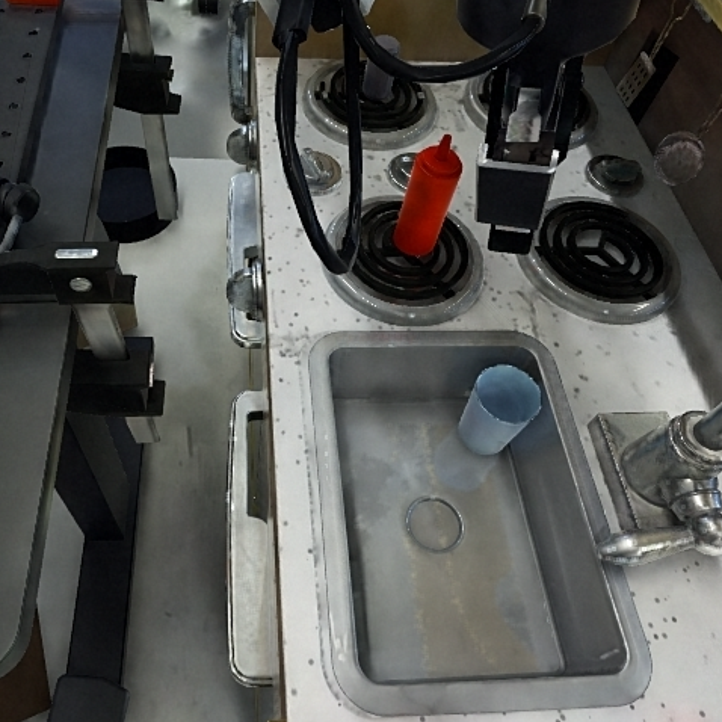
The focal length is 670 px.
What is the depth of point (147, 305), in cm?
119.7
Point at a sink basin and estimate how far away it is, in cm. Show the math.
Location: (461, 601)
Edge pixels: (465, 331), (495, 712)
Span in pixels = sqrt((495 - 465)**2 + (712 - 331)**2) = 382 px
Physical span ~ 25.0 cm
Distance from the camera = focal length * physical span / span in pixels = 670 * 25.0 / 382 = 43.8 cm
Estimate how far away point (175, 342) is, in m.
1.156
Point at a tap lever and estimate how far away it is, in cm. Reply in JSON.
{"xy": [629, 549], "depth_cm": 39.0}
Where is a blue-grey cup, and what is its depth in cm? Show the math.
Location: (497, 404)
Edge pixels: (462, 441), (528, 374)
Span in pixels = sqrt((528 - 462)**2 + (441 - 374)**2) = 94 px
Physical span ~ 7.4 cm
Distance from the camera = focal length * physical span / span in pixels = 670 * 7.4 / 94 = 52.7 cm
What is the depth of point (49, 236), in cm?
35.5
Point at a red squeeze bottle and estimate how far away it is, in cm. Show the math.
Location: (420, 221)
Edge pixels: (406, 187), (451, 202)
Span in pixels = sqrt((451 - 406)**2 + (202 - 187)**2) = 47 px
Physical span ~ 3.4 cm
Distance from the camera = focal length * physical span / span in pixels = 670 * 3.4 / 47 = 48.5 cm
